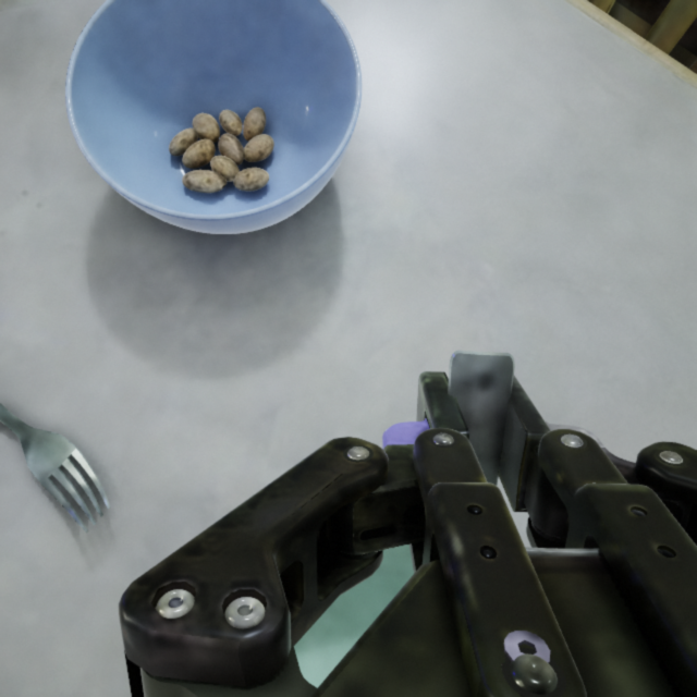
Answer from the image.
> what is distance of the fork at pixel x=44, y=460 to the camera
(Unit: cm)
32.7
> Quick check: how far is the fork at pixel x=44, y=460 from pixel x=684, y=454 in cm?
31.9
> Say which is nearer to the lens: pixel x=610, y=564 or pixel x=357, y=80.
pixel x=610, y=564
